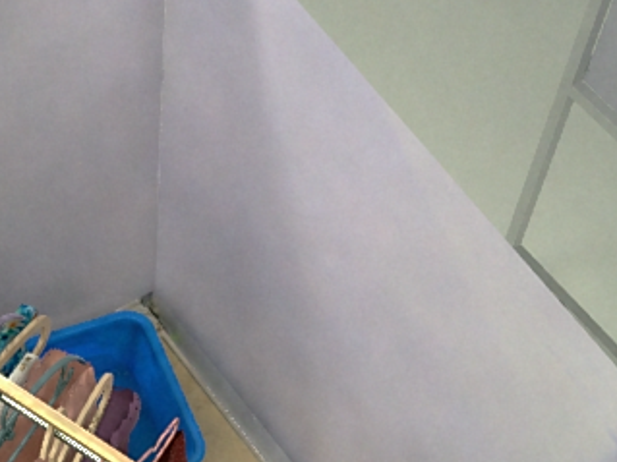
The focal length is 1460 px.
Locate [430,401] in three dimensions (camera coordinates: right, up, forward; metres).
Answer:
(0.161, -0.225, 1.923)

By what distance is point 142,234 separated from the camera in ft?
8.023

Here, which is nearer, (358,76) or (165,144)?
(358,76)

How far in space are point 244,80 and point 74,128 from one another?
30.8 cm

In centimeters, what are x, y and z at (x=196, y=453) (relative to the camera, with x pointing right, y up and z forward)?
(-17.2, -34.1, 224.1)

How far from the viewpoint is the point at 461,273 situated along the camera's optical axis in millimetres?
1719

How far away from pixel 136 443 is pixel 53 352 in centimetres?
38.7

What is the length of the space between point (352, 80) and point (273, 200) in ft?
1.178

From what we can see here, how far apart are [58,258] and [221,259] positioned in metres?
0.265

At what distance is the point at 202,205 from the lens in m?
2.266

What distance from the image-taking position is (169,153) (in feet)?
7.493

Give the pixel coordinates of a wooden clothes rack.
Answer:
[14,397]

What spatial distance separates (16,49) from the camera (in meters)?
1.937

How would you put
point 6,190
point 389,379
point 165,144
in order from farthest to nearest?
point 165,144 > point 6,190 > point 389,379

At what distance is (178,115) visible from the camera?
7.187ft

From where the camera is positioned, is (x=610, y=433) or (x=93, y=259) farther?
(x=93, y=259)

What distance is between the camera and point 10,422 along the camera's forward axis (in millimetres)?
1838

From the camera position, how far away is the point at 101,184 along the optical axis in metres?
2.272
